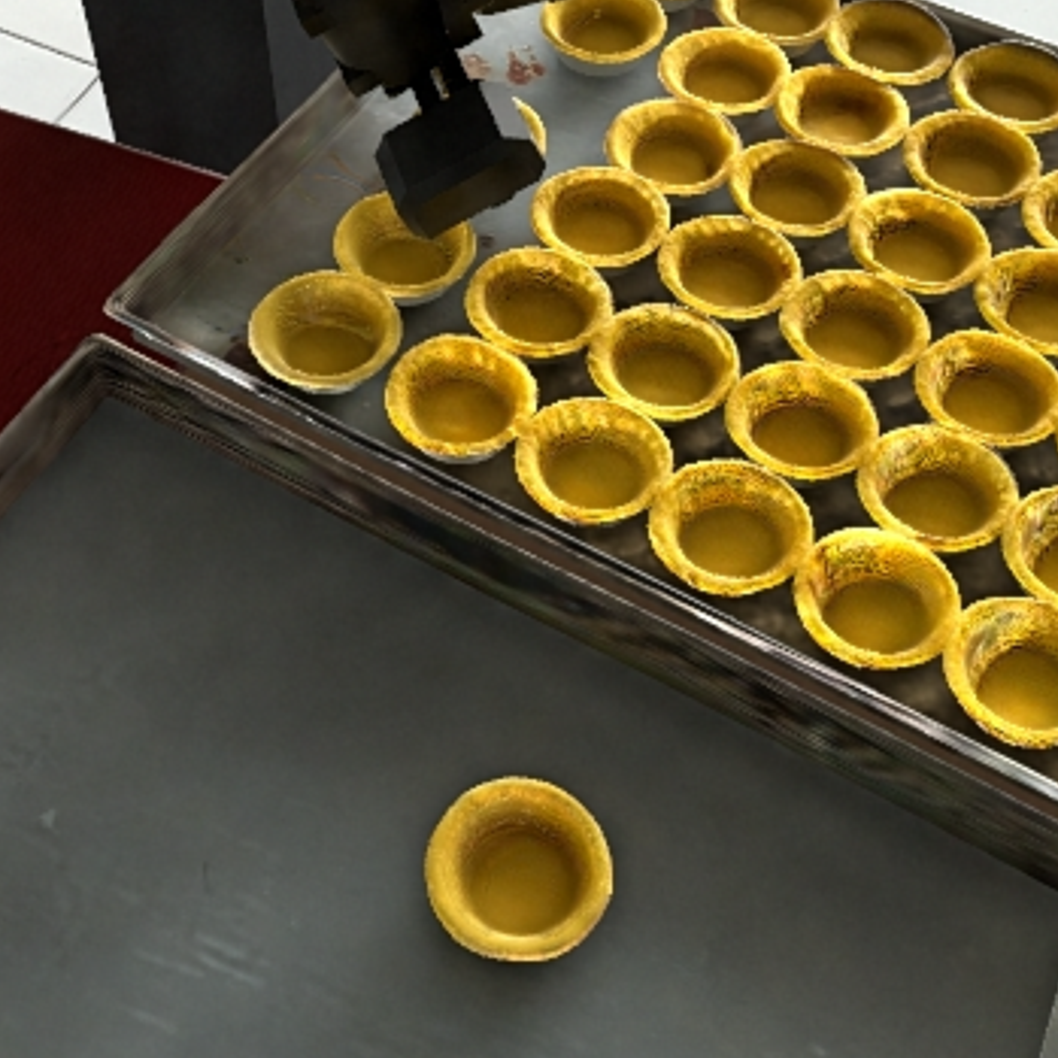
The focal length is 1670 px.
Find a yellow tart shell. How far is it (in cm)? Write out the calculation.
Position in the image: (522, 877)
Edges: (424, 870), (611, 870)
Size in pixels = 611 - 424 = 187 px
True size ≈ 6.6 cm
Distance from the camera = focal length * true size / size in pixels = 1670 * 6.6 / 187 = 58.9 cm
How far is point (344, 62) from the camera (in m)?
0.701
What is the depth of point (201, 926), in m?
0.599
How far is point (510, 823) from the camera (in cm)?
61.3
